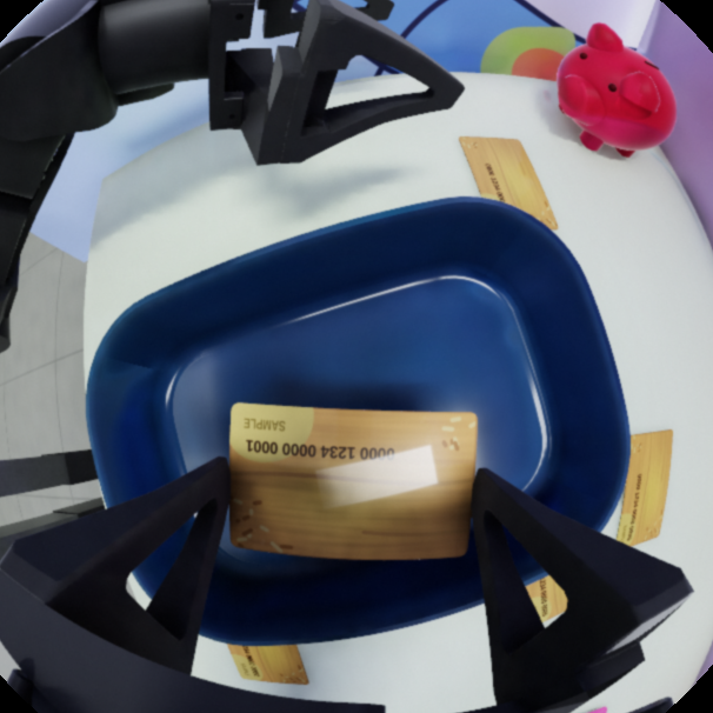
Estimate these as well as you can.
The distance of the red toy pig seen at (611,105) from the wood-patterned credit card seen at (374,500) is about 30 cm.
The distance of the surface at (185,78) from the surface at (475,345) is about 20 cm.
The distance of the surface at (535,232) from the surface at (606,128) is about 17 cm.
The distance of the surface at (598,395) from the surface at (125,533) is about 18 cm.
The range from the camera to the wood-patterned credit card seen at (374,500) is 10 cm.
